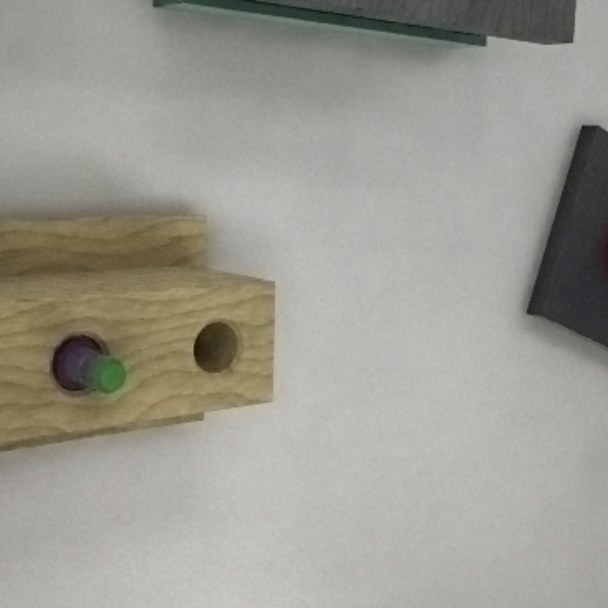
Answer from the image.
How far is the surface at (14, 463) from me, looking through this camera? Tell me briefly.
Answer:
Looks like 380 millimetres.
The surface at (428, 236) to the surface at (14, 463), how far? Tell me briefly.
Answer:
Close to 204 millimetres.
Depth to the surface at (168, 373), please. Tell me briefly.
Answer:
342 millimetres or so.
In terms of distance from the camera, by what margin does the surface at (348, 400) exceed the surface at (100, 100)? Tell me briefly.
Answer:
Something like 89 millimetres.
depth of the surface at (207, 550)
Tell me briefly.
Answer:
About 435 millimetres from the camera.
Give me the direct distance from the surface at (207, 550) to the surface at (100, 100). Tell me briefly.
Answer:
Around 178 millimetres, point to point.
